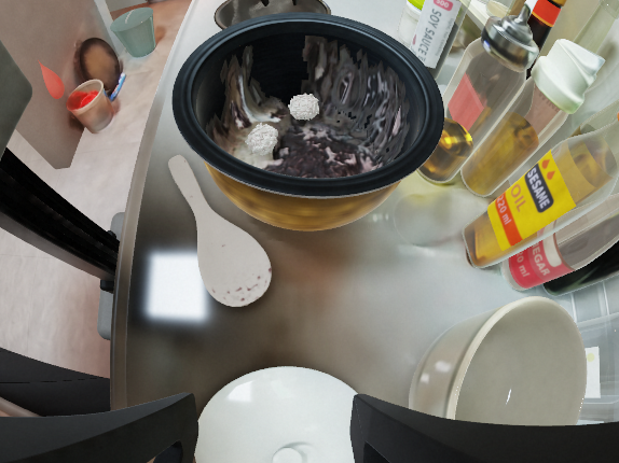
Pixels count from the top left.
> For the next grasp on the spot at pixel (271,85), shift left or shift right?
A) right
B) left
B) left
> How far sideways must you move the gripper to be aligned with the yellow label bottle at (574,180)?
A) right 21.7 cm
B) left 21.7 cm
A) right 21.7 cm
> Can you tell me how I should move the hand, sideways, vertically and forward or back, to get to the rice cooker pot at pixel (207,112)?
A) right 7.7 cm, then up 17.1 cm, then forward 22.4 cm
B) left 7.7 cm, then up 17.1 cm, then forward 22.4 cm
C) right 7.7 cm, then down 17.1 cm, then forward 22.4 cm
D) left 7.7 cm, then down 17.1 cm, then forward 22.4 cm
B) left 7.7 cm, then up 17.1 cm, then forward 22.4 cm
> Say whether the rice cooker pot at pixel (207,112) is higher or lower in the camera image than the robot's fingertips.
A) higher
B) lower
A) higher
